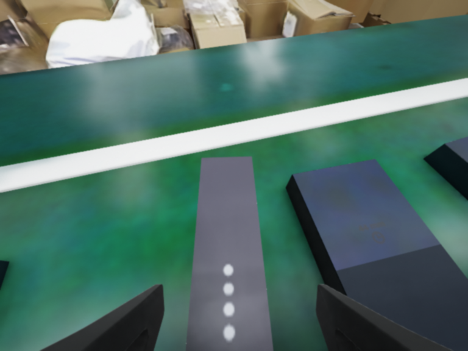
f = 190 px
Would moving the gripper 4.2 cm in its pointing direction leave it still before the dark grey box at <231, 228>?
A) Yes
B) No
B

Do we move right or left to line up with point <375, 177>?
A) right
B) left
A

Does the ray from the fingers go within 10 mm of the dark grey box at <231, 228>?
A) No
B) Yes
A

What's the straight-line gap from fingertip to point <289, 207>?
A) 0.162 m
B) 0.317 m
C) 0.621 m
A

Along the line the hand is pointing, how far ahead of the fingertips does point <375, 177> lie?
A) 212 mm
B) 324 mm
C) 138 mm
C

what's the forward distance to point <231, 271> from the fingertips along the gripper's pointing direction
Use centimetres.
1.1 cm

